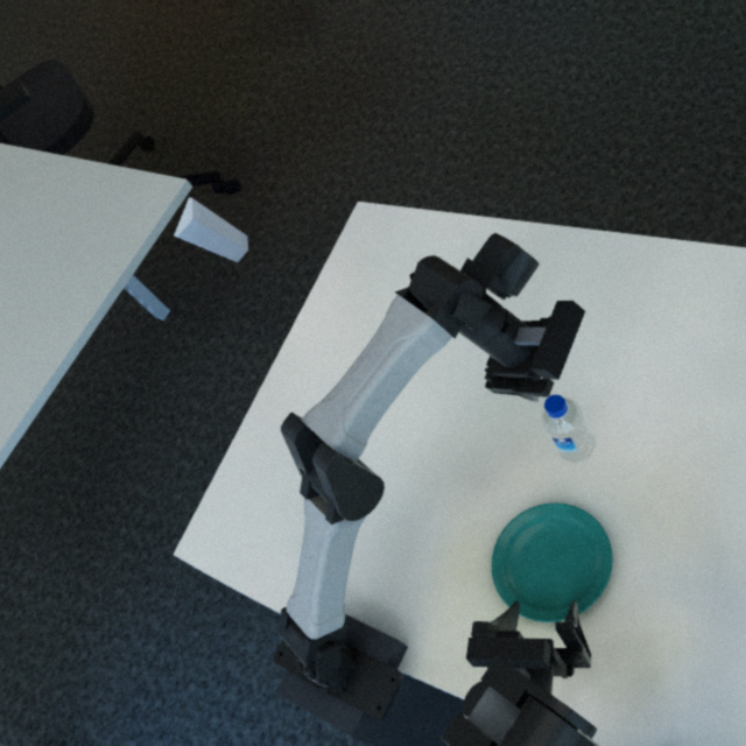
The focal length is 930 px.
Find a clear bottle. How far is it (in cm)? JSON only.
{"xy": [576, 427], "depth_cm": 128.7}
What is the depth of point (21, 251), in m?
2.17
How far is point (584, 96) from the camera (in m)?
2.78
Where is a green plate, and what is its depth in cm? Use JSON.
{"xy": [527, 557], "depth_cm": 131.7}
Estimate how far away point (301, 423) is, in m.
1.04
